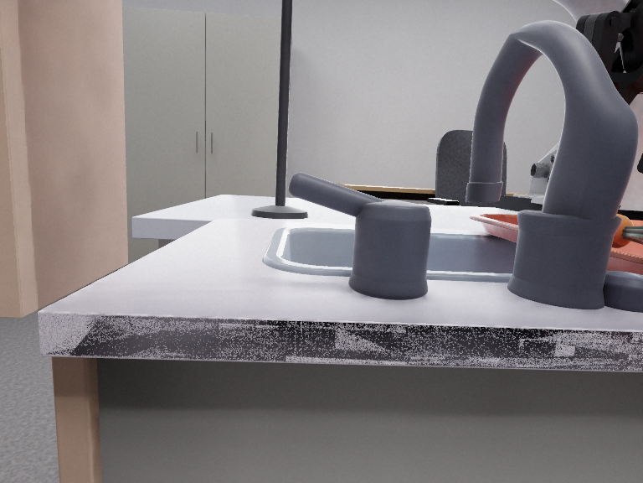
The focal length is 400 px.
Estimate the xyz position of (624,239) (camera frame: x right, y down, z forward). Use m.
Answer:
(0.231, -0.002, 0.304)

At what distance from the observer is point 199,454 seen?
17.1 centimetres

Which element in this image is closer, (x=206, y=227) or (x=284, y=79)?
(x=206, y=227)

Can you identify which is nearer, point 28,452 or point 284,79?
point 284,79

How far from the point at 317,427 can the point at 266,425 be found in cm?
2.2

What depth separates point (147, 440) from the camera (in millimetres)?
168

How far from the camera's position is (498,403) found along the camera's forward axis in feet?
0.568

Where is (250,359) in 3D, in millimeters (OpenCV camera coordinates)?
(-27, 45, 152)

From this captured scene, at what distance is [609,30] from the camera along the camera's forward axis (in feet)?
0.839

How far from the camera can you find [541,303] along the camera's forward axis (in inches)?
7.33

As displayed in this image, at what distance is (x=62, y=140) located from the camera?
0.155m

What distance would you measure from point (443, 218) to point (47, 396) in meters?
1.463

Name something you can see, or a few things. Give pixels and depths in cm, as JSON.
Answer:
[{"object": "faucet handle", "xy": [382, 270], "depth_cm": 17.9}]

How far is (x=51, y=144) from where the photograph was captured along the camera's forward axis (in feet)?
0.488

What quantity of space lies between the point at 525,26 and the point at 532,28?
11mm

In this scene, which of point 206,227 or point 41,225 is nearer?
point 41,225

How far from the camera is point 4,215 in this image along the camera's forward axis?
0.430 feet

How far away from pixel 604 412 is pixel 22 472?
1342 millimetres
